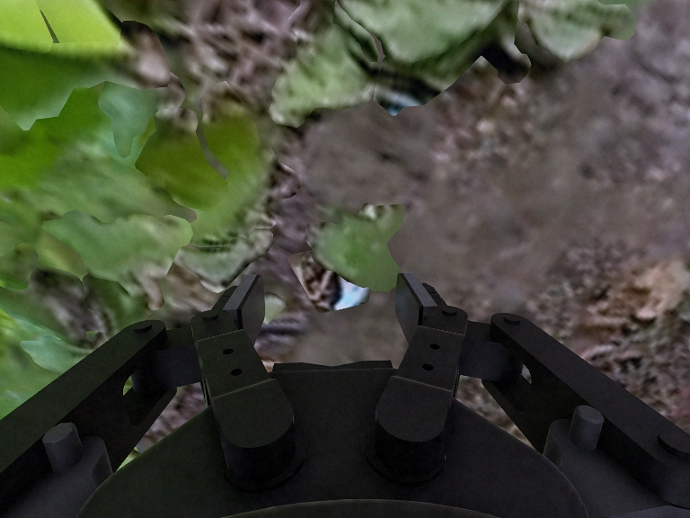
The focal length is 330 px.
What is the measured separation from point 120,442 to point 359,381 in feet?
0.204

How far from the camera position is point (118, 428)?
3.26 inches

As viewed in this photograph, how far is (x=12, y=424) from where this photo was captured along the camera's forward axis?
6.6 centimetres

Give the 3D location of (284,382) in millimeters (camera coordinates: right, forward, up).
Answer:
(-14, 79, -29)

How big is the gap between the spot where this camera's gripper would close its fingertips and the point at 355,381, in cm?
7.6

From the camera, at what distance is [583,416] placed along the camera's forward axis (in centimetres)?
6.9

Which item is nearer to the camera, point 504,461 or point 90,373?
point 504,461

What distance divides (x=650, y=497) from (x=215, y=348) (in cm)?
9.2

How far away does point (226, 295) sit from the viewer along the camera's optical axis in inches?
5.34

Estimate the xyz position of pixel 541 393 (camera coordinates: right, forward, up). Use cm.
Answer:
(5.0, 8.6, -3.5)

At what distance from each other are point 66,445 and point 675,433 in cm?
11.5

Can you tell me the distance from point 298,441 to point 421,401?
0.024 metres

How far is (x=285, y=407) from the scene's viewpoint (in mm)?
60

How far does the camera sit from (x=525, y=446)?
6.3cm

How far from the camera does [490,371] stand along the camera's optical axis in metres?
0.107

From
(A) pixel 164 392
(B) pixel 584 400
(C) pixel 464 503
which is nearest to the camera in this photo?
(C) pixel 464 503

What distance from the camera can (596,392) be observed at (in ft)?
0.246

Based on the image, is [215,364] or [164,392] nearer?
[215,364]

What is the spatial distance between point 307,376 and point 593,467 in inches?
2.41

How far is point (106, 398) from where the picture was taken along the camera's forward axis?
79 mm

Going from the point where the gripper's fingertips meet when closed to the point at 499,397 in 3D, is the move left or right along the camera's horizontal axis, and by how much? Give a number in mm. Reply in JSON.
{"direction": "right", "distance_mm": 55}

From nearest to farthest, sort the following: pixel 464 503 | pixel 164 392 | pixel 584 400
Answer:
1. pixel 464 503
2. pixel 584 400
3. pixel 164 392

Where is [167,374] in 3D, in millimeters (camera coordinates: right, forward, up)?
(-54, 102, -35)

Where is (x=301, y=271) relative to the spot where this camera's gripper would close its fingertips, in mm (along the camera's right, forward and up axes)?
(-15, 10, 10)

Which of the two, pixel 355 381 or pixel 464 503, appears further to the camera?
pixel 355 381
